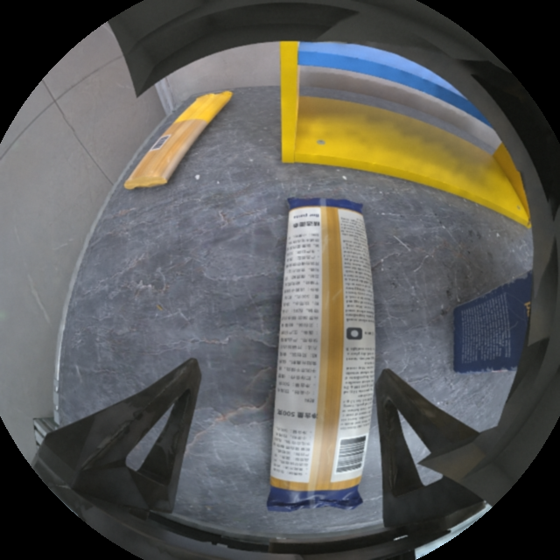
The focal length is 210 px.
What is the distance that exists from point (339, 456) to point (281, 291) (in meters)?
0.142

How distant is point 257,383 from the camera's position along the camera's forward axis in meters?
0.158

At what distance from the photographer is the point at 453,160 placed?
242mm

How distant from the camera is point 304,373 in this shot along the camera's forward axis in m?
0.137

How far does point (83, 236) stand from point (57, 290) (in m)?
0.106

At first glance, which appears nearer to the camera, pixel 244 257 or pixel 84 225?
pixel 244 257

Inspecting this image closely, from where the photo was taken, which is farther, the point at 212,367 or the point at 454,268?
the point at 454,268

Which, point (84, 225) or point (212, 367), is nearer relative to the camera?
point (212, 367)

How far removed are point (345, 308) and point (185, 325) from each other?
13.5cm

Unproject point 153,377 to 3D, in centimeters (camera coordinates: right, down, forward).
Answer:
(-11.5, 8.9, 15.7)

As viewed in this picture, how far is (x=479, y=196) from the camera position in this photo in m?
0.215

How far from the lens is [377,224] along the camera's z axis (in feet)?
0.685

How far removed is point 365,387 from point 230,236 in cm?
17.8

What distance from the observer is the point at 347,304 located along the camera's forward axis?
0.152 m

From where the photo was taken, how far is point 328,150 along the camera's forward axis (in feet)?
0.755

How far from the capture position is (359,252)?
169mm

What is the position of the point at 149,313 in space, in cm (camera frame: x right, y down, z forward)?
(-12.6, 3.2, 17.9)
